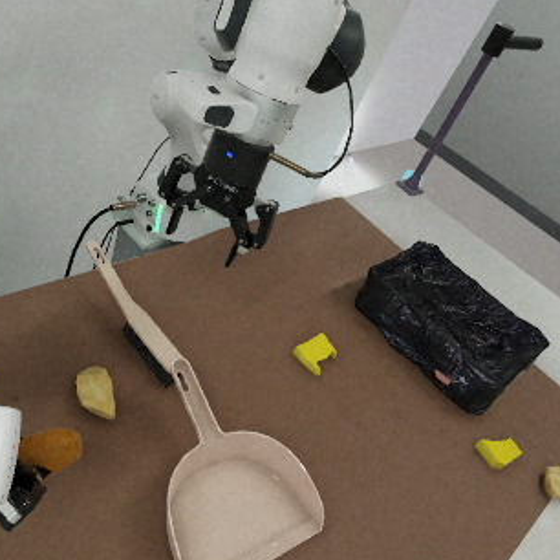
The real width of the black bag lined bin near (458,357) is 334 millimetres.
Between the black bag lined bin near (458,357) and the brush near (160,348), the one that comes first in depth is the brush.
